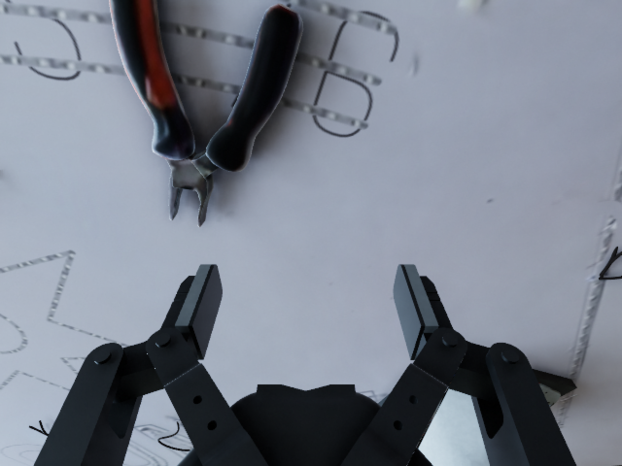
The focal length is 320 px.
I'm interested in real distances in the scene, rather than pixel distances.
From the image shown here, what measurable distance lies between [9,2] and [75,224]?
161mm

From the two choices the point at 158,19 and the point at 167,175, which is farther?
the point at 167,175

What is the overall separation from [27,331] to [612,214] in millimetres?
609

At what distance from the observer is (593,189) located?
257 millimetres

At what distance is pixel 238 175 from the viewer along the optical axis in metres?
0.25

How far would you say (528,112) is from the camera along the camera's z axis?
8.70 inches

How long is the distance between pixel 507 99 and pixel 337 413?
0.22 m

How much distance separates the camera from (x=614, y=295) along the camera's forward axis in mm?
334

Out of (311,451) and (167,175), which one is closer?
(311,451)

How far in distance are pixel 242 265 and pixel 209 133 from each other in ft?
0.42

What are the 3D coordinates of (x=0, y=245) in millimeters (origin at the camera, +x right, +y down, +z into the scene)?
(-286, 11, 299)

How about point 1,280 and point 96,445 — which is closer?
point 96,445

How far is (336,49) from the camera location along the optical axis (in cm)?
20.2

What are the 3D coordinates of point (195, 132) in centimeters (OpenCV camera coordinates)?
(-8.3, -7.2, 23.4)

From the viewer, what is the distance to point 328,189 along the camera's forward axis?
0.26m

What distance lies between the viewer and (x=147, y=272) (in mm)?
319

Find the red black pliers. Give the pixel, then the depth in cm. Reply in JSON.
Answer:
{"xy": [155, 87], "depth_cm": 19.6}

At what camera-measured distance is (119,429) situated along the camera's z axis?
0.358 ft
